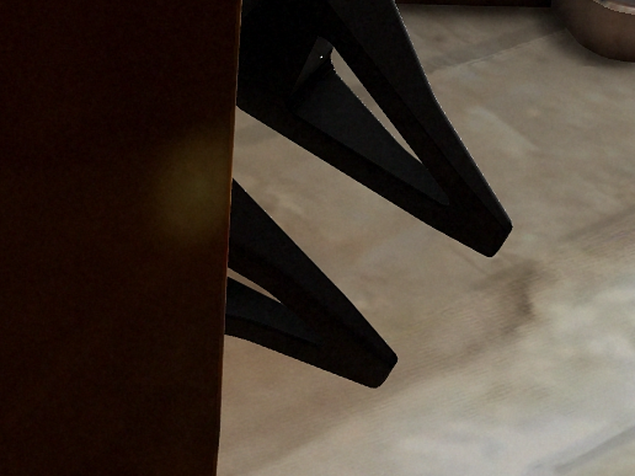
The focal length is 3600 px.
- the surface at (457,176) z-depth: 0.785 m.
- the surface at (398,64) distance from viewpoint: 0.781 m.
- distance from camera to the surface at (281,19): 0.793 m.
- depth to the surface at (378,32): 0.780 m.
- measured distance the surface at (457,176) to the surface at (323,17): 0.045 m.
